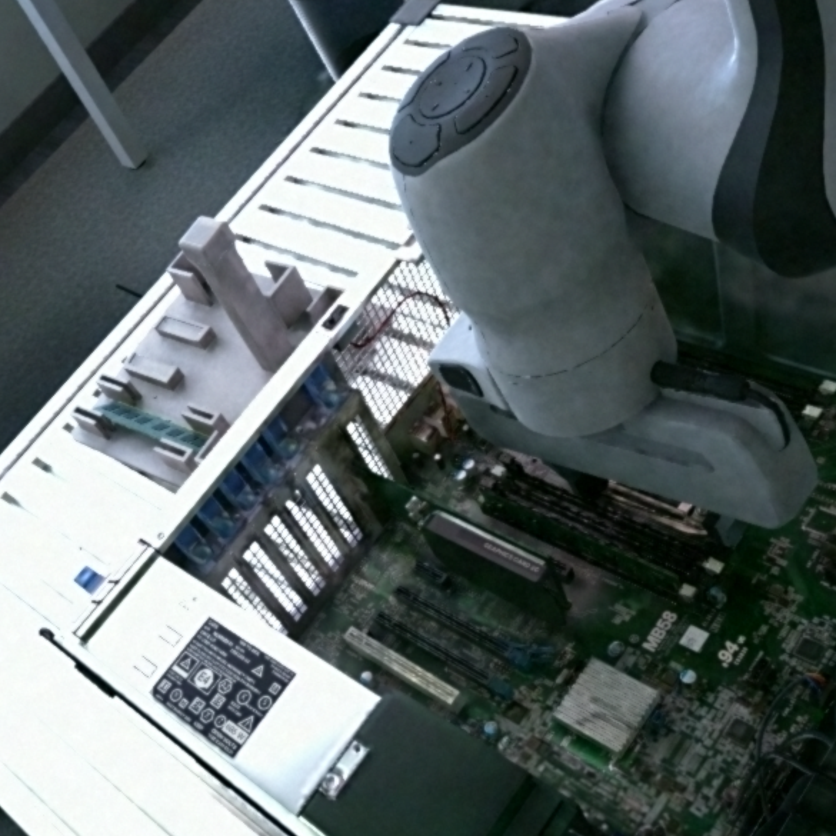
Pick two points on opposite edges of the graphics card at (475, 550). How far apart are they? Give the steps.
Real size ≈ 15.0 cm
Opposite edges: (353, 485), (568, 600)
Apparent size = sqrt((568 - 353)^2 + (600 - 485)^2) = 244 px
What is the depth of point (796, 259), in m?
0.414
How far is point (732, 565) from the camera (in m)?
0.604
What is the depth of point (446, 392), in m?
0.717
